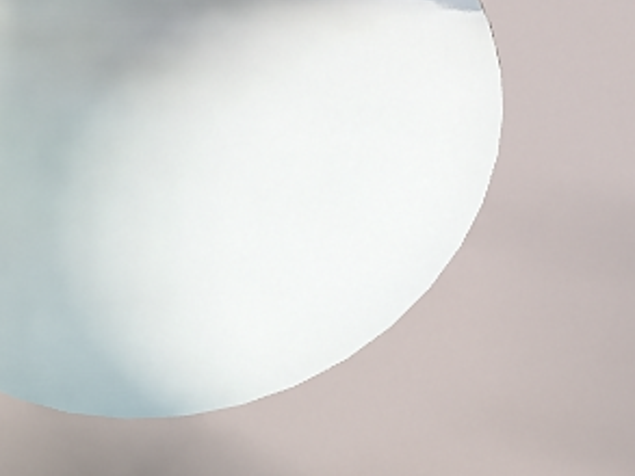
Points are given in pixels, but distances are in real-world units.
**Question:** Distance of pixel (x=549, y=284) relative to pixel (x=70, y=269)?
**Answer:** 6.8 centimetres.

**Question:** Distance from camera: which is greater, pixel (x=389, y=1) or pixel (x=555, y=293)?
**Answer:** Pixel (x=389, y=1).

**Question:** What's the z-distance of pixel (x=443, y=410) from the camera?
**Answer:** 11.8 centimetres.

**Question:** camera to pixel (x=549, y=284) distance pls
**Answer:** 12.1 centimetres.

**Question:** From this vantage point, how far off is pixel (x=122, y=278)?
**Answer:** 16.8 centimetres.

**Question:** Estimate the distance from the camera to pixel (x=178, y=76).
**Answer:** 17.6 centimetres.

